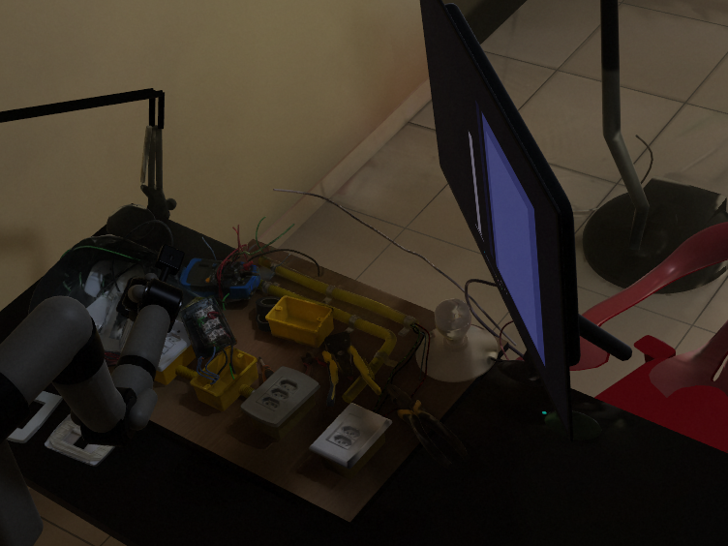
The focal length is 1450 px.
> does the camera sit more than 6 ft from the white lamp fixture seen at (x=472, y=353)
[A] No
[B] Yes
B
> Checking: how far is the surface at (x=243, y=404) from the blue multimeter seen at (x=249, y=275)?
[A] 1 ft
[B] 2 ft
A
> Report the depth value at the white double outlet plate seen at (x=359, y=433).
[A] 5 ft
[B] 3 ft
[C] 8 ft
C
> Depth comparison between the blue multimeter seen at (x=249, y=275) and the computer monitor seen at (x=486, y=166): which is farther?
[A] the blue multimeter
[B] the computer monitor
A
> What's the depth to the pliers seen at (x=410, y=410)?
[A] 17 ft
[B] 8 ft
B
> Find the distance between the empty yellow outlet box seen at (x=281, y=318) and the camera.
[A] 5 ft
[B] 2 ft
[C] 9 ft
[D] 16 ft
C
